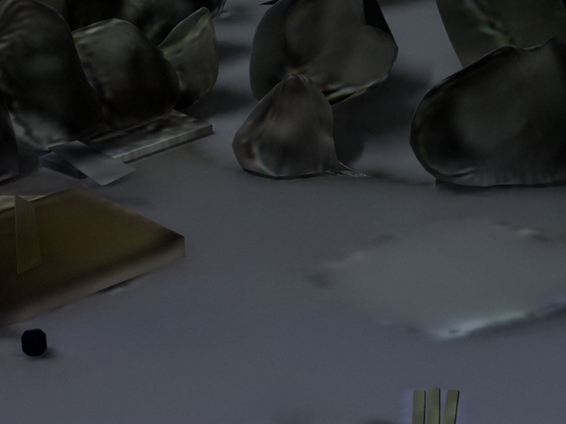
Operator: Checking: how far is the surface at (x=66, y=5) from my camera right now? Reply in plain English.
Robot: It's about 129 centimetres away.
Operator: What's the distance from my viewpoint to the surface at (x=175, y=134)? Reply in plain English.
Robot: Somewhere near 121 centimetres.
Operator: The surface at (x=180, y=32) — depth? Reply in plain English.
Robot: It's 126 centimetres away.
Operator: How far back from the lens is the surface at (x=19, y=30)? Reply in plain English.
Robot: The surface at (x=19, y=30) sits about 119 centimetres away.
